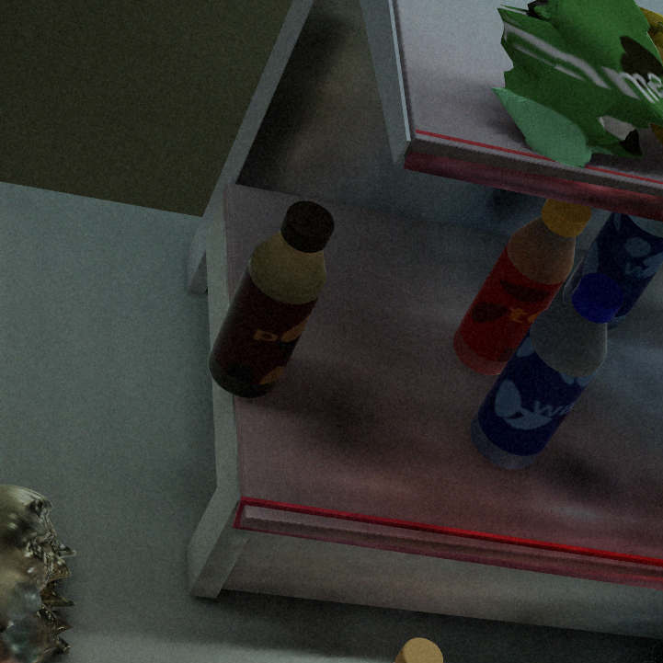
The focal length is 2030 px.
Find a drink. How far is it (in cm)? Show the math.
Location: (541, 376)
Opposite edges: (516, 347), (582, 391)
Apparent size = √((582 − 516)² + (391 − 347)²) = 79 px
Physical size ≈ 6.8 cm
Distance from the camera = focal length × physical size / apparent size = 2030 × 6.8 / 79 = 174.7 cm
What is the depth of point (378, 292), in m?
1.882
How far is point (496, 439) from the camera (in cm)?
178.2
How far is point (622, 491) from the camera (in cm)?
184.8
